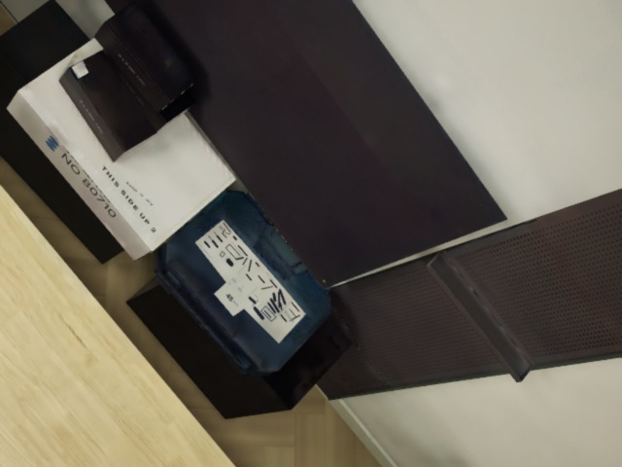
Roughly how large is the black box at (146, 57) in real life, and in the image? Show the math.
Actual span ≈ 20.3 cm
Opposite edges: (112, 16), (178, 96)
Apparent span = √((178 - 112)² + (96 - 16)²) = 104 px
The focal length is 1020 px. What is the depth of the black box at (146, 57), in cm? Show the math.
Depth = focal length × actual span / apparent span = 1020 × 20.3 / 104 = 199.1 cm
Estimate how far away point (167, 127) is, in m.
2.211
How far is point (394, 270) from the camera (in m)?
2.211
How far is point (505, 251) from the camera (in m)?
1.914
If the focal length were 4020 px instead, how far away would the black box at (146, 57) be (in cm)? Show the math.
Depth = focal length × actual span / apparent span = 4020 × 20.3 / 104 = 784.7 cm
